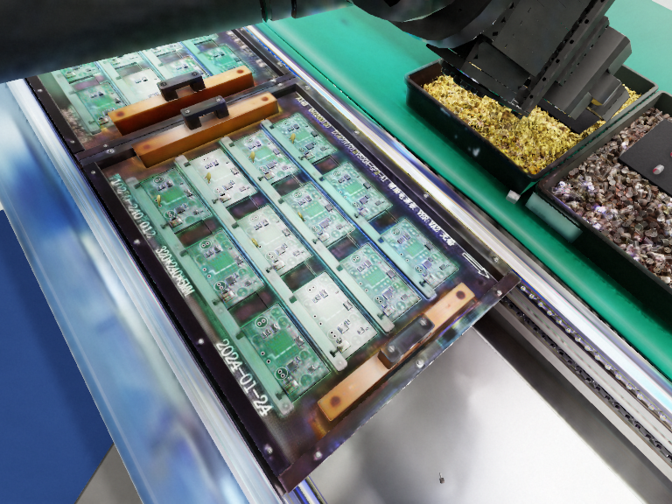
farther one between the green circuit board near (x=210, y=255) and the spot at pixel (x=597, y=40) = the green circuit board near (x=210, y=255)
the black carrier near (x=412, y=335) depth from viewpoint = 24.1 centimeters
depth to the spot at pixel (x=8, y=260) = 116.2 centimeters
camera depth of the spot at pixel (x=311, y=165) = 35.9 centimeters
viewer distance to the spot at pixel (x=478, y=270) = 30.4 centimeters
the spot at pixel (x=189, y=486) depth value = 23.2 centimeters
